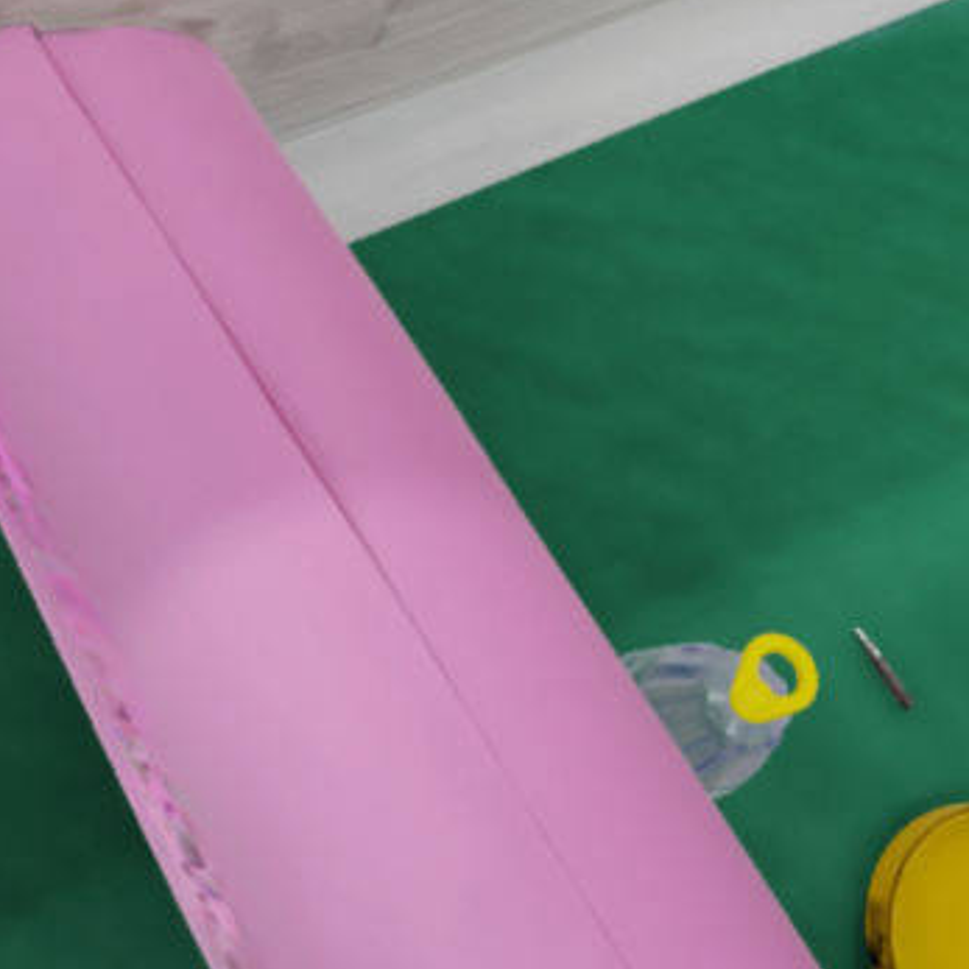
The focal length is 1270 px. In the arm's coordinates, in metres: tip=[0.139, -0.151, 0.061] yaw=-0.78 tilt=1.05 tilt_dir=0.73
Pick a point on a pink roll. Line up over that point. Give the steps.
Pink roll: at (344, 624)
Where the gripper would land: (296, 682)
Error right in the picture: about 0.011 m
Error up in the picture: about 0.012 m
Picture right, in the arm's axes = (cos(yaw), sin(yaw)) = (cos(-0.78), sin(-0.78)) = (0.711, -0.703)
Picture up, in the arm's axes = (-sin(yaw), cos(yaw)) = (0.703, 0.711)
Move = error right * picture right + error up * picture up = 0.011 * (0.711, -0.703) + 0.012 * (0.703, 0.711) = (0.016, 0.001) m
Target = tip + move = (0.139, -0.151) + (0.016, 0.001) = (0.155, -0.150) m
Length of the move = sqrt(0.016^2 + 0.001^2) = 0.016 m
Lined up already (within 0.02 m)? 0.016 < 0.02, so yes
